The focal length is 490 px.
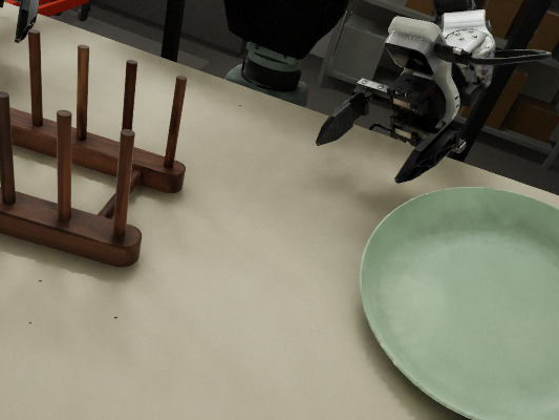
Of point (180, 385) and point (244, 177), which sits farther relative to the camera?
point (244, 177)

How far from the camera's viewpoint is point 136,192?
0.397 meters

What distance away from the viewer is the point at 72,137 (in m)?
0.403

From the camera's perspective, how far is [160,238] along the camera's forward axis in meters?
0.361

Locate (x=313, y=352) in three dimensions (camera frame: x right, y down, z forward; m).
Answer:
(0.022, 0.091, 0.313)

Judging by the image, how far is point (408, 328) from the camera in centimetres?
34.2

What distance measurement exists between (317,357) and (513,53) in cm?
40.0

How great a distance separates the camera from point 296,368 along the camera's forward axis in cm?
30.0

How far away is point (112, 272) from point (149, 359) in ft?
0.237

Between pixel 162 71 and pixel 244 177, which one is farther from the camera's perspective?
pixel 162 71

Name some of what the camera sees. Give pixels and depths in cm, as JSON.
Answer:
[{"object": "wooden dish rack", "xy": [65, 226], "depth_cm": 32.0}]

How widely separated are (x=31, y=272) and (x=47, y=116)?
20.2cm

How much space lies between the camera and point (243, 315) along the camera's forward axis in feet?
1.058

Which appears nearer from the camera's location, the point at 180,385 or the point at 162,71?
the point at 180,385

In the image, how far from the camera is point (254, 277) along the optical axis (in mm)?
353

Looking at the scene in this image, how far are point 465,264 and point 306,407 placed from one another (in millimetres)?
175

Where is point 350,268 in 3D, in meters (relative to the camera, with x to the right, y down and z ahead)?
(0.057, 0.047, 0.389)

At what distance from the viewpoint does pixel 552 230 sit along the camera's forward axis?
0.380 meters
